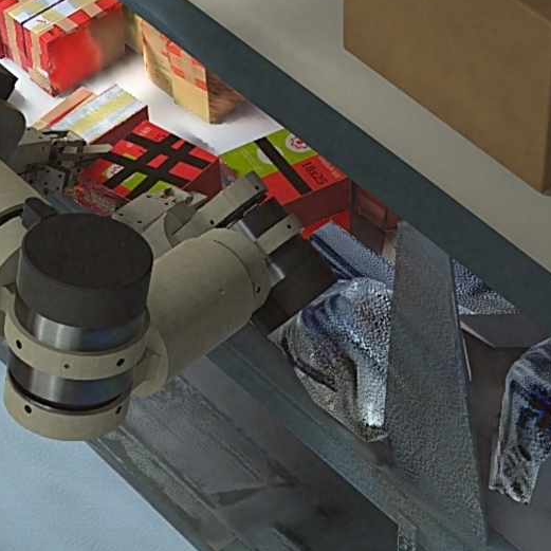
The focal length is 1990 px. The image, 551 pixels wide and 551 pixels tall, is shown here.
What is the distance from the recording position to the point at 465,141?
6.154 feet

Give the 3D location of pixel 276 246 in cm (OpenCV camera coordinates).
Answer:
(0.1, -2.7, 189.4)

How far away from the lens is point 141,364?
5.714 ft

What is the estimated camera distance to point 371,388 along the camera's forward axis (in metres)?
2.216

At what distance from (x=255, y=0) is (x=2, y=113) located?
13.05 inches

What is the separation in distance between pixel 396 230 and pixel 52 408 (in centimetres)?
89.9

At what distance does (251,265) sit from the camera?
6.076ft

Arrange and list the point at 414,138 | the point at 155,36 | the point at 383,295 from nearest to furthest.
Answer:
the point at 414,138
the point at 383,295
the point at 155,36

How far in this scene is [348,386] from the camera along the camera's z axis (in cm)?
224.3

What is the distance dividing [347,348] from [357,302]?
0.053 meters

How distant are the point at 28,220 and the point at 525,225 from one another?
1.473 feet

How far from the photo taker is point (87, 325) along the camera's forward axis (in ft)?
5.287

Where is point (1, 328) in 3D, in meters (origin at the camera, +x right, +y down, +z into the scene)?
(-0.233, 0.045, 1.710)

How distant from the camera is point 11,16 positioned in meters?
2.658

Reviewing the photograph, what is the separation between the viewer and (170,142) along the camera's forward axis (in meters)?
2.413

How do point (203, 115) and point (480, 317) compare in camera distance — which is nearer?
point (480, 317)

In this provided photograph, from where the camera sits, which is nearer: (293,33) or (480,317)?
(293,33)

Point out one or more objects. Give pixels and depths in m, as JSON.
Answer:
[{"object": "red box", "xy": [95, 24], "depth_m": 2.667}]
